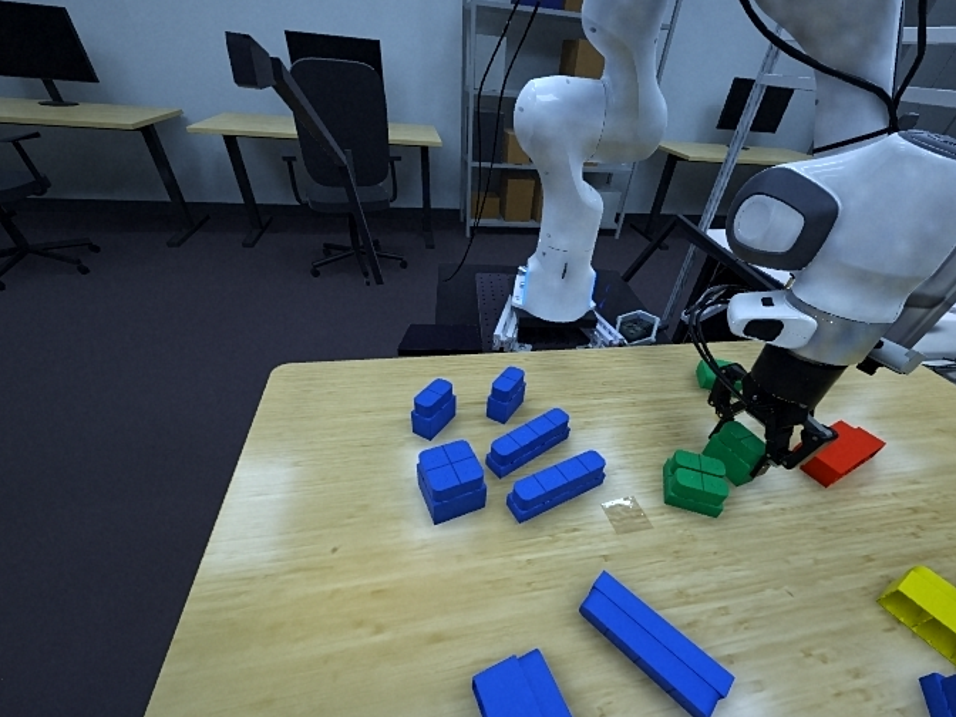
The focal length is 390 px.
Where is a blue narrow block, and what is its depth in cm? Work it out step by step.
Location: (694, 667)
Opposite edges: (638, 667), (671, 626)
Size in pixels = √((671 − 638)² + (667 − 626)²) = 53 px
Actual size ≈ 4.7 cm
Depth = focal length × actual size ÷ size in pixels = 390 × 4.7 ÷ 53 = 34.6 cm
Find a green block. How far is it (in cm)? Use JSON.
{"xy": [749, 450], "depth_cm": 49.0}
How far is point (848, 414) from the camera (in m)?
0.652
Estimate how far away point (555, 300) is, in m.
0.799
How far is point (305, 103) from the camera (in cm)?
52.9
